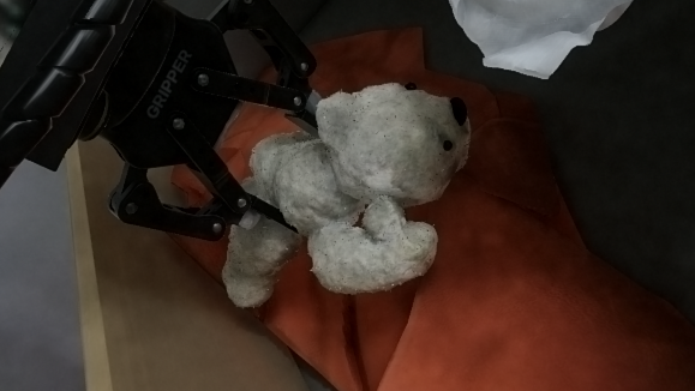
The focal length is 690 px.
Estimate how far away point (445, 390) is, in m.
0.335
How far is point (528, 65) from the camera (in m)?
0.200
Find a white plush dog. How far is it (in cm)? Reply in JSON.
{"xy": [406, 139], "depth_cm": 33.8}
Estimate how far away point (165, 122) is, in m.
0.344
